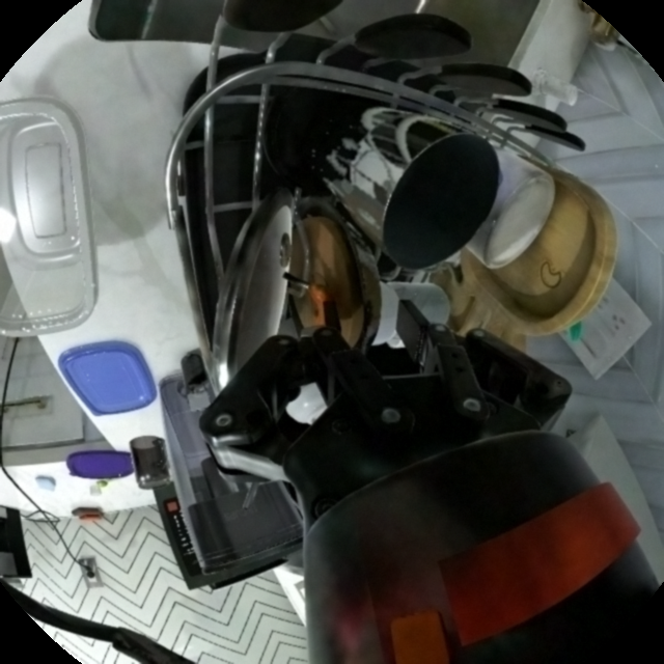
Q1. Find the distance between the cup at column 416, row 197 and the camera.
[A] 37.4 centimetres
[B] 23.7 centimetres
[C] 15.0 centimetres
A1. C

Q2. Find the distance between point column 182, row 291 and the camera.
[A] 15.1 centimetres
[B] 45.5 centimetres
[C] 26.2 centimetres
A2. C

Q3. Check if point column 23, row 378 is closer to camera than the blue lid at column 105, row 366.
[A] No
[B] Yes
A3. A

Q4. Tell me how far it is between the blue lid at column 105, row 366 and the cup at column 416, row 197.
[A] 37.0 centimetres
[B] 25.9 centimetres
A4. A

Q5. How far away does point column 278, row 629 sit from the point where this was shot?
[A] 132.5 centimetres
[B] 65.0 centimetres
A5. B

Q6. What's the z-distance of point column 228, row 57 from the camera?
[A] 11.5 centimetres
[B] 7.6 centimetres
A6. A

